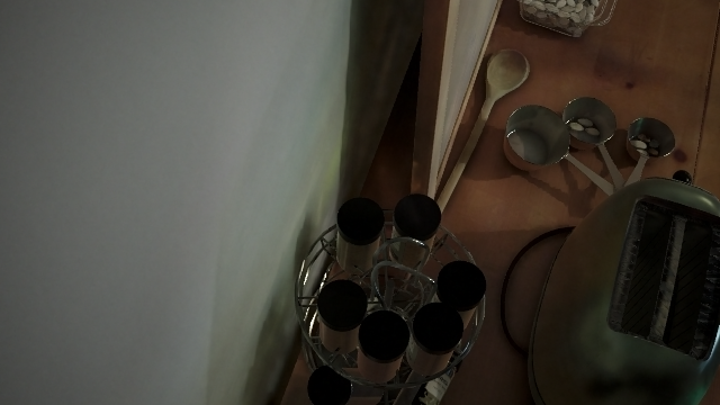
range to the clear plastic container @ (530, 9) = 1094 mm
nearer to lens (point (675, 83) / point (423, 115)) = Point (423, 115)
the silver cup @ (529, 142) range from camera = 1034 mm
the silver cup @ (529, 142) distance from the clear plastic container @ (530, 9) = 198 mm
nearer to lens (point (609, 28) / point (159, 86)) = Point (159, 86)
